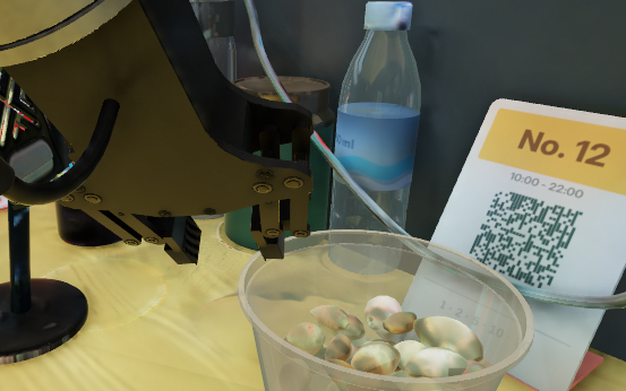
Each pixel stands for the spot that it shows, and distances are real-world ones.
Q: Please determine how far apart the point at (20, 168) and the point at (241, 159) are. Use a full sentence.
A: As the crow flies, the point at (20, 168) to the point at (241, 159) is 21.4 centimetres.
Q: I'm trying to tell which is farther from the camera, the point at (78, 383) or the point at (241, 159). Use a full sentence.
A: From the camera's viewpoint, the farther of the point at (78, 383) and the point at (241, 159) is the point at (78, 383).
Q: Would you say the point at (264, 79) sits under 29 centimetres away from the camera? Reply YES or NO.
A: NO
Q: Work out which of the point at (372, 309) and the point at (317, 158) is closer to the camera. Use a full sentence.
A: Between the point at (372, 309) and the point at (317, 158), the one closer to the camera is the point at (372, 309).
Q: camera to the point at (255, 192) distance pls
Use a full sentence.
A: Looking through the camera, the point at (255, 192) is about 17.0 centimetres away.
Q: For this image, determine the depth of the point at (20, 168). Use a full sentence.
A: The point at (20, 168) appears at a camera distance of 30.1 centimetres.
